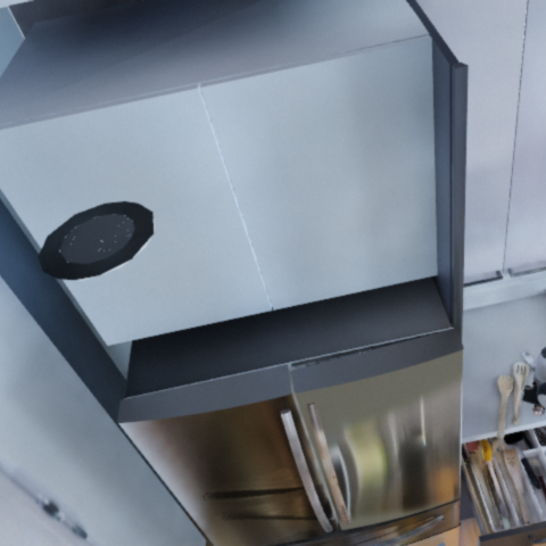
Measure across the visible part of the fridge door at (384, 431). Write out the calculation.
Physical size ≈ 45.4 cm
Opposite edges: (313, 447), (461, 416)
Size in the image = √((461 - 313)² + (447 - 416)²) = 151 px
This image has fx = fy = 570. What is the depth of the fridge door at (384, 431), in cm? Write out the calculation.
Depth = focal length · physical size / size in the image = 570 · 45.4 / 151 = 171.4 cm
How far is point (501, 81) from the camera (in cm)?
154.5
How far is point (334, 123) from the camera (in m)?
1.218
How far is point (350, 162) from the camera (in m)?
1.290
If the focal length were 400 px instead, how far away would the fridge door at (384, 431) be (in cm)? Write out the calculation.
Depth = focal length · physical size / size in the image = 400 · 45.4 / 151 = 120.3 cm
